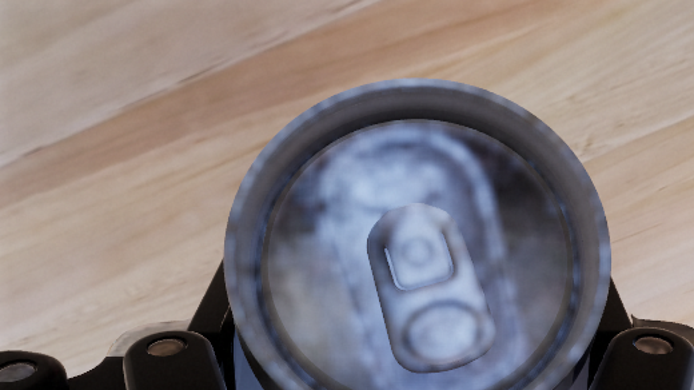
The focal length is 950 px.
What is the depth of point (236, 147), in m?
0.320
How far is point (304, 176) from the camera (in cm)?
13.2
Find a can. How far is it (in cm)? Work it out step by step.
Pixel: (426, 302)
Edges: (224, 279), (609, 279)
Size in pixels = 609 - 224 = 385 px
Physical size ~ 5.0 cm
Depth = focal length * physical size / size in pixels = 950 * 5.0 / 385 = 12.3 cm
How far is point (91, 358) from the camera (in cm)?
36.6
